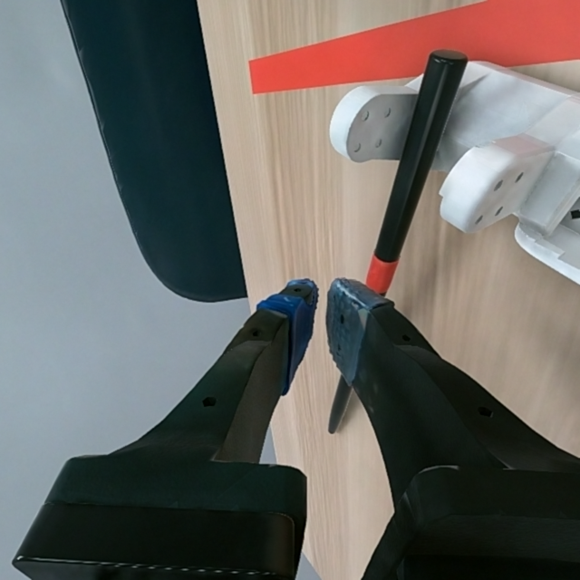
end effector lateral offset to the black rod at <399, 210> ... Right: 0.031m
point <419, 218> left-right relation to gripper ... Right
side offset from the gripper to point <575, 235> ... Right: 0.083m
camera-to-black rod at <399, 210> distance ... 0.139m
claw tip to point <321, 259> distance ... 0.130m
